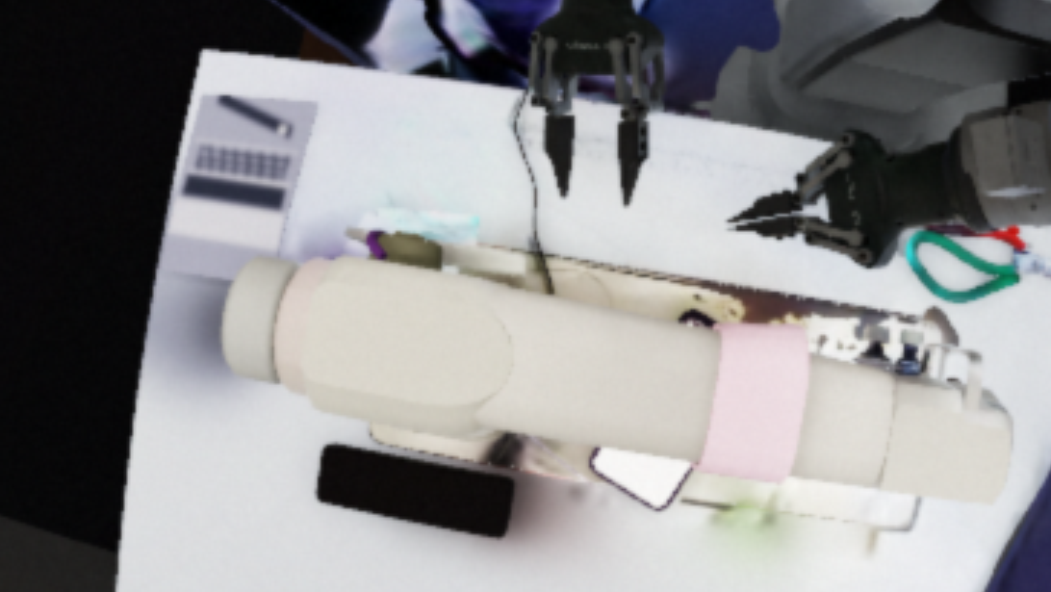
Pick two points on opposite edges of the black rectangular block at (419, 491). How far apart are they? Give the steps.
Actual size ~ 16.5 cm
Opposite edges: (318, 472), (510, 509)
Size in the image = sqrt((510 - 318)**2 + (509 - 472)**2) = 196 px
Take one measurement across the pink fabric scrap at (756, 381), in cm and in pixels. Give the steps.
Actual size ~ 9.1 cm
Opposite edges: (740, 479), (766, 323)
Size in the image = sqrt((766 - 740)**2 + (479 - 323)**2) = 158 px
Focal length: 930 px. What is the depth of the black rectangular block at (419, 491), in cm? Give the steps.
Depth = focal length * actual size / size in the image = 930 * 16.5 / 196 = 78.3 cm
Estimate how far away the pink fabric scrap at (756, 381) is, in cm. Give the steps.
Depth = focal length * actual size / size in the image = 930 * 9.1 / 158 = 53.6 cm
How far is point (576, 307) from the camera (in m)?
0.537
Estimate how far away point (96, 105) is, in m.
1.587
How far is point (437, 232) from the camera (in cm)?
78.5
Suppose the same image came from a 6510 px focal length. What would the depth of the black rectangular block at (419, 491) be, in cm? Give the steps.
Depth = focal length * actual size / size in the image = 6510 * 16.5 / 196 = 548.0 cm
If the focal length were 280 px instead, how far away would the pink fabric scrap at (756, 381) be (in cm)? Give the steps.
Depth = focal length * actual size / size in the image = 280 * 9.1 / 158 = 16.1 cm
